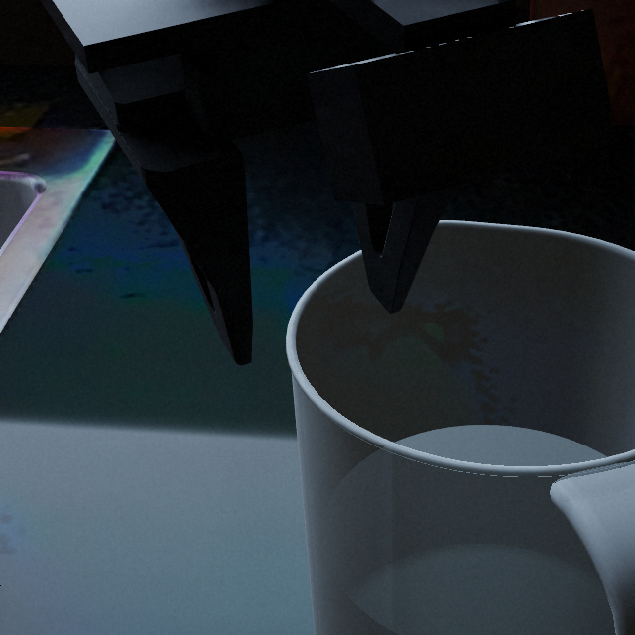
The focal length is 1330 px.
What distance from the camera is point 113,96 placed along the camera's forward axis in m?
0.285

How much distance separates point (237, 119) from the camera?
27.2 cm

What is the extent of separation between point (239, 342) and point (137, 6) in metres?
0.092

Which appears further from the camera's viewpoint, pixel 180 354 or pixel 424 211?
pixel 180 354

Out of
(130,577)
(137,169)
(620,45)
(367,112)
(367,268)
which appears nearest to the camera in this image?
(367,112)

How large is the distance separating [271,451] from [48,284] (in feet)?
0.580

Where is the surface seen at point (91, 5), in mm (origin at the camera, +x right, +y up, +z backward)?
(-46, 63, -269)

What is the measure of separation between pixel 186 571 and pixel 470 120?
0.307 m

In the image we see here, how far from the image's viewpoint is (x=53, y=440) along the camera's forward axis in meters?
0.550

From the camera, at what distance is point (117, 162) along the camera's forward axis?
76.7 centimetres

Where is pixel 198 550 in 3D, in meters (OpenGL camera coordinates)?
(-0.044, -0.086, -0.491)

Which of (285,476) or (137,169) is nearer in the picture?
(137,169)

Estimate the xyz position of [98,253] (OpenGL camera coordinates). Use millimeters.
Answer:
(-111, 33, -679)

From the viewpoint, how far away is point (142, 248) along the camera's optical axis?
0.682 meters

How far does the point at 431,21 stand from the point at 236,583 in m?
0.304

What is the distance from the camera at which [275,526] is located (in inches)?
19.73

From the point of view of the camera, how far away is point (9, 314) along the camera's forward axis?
24.73 inches

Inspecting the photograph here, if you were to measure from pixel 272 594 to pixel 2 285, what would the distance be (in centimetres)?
25.2

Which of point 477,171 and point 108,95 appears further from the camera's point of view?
point 108,95

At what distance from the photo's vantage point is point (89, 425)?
21.94 inches

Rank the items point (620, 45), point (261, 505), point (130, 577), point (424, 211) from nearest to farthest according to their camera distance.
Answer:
point (424, 211)
point (130, 577)
point (261, 505)
point (620, 45)

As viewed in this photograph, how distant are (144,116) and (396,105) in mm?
93

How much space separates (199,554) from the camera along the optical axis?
49.0cm
